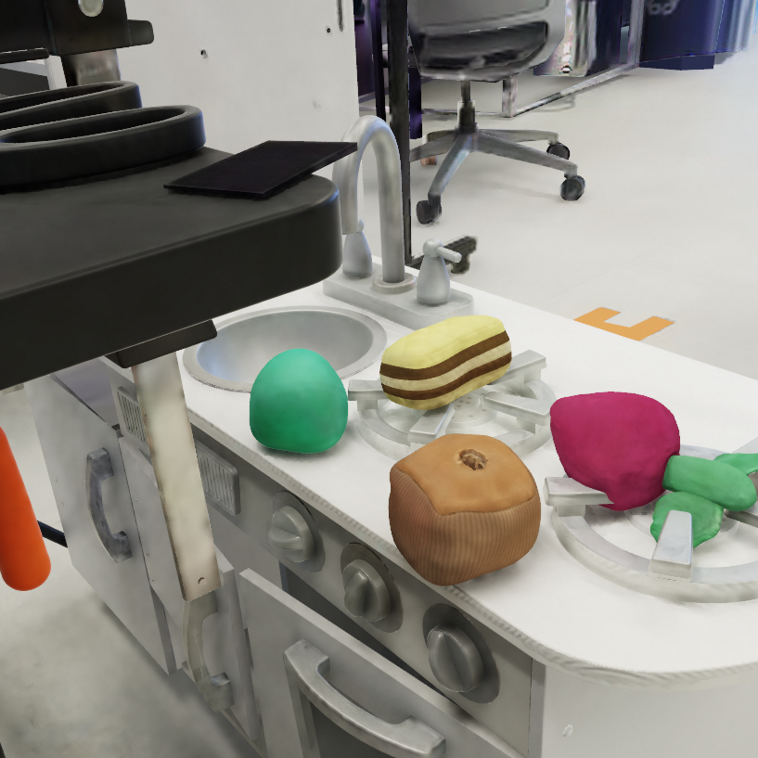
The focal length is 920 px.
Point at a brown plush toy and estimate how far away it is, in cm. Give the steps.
Location: (451, 535)
Opposite edges: (390, 531), (535, 479)
Size in pixels = √((535 - 390)² + (531 - 479)²) = 154 px
True size ≈ 7.8 cm
Depth = focal length × true size / size in pixels = 920 × 7.8 / 154 = 46.6 cm
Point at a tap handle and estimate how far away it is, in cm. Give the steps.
Location: (430, 264)
Opposite edges: (433, 303), (443, 245)
Size in pixels = √((443 - 433)² + (303 - 245)²) = 59 px
True size ≈ 4.7 cm
Depth = focal length × true size / size in pixels = 920 × 4.7 / 59 = 73.3 cm
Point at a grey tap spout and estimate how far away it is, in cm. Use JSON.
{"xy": [366, 134], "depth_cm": 68.5}
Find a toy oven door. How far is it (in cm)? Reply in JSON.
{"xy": [351, 746], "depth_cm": 63.6}
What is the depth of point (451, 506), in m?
0.436
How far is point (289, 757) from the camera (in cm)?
70.5
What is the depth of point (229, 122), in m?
0.788
